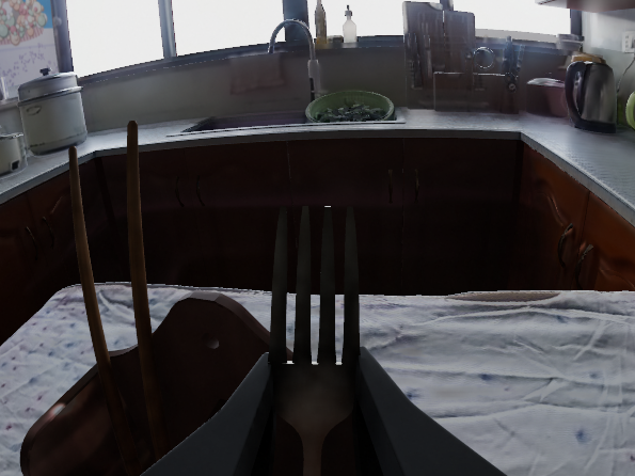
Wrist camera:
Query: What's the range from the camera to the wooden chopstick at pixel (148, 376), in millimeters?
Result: 148 mm
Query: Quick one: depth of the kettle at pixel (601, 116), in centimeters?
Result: 110.3 cm
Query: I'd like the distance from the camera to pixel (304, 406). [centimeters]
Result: 10.4 cm
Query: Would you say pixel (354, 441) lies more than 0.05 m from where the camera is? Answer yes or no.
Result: yes
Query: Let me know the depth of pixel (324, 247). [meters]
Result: 0.098 m
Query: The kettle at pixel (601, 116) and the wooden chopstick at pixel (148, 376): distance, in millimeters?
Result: 1442 mm
